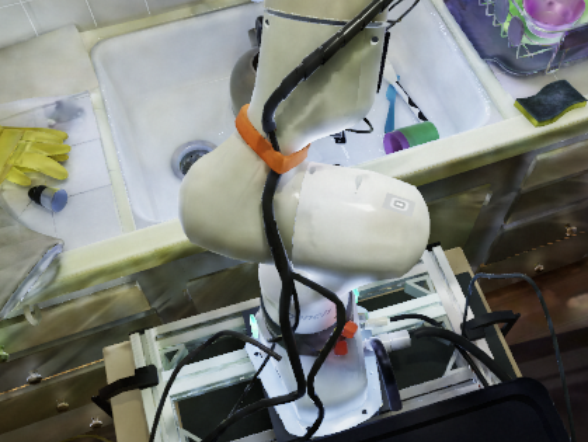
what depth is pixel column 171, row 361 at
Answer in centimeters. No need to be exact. 95 centimeters
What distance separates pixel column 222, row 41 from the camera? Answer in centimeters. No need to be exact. 145 centimeters
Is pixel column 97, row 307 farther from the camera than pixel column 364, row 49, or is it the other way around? pixel column 97, row 307
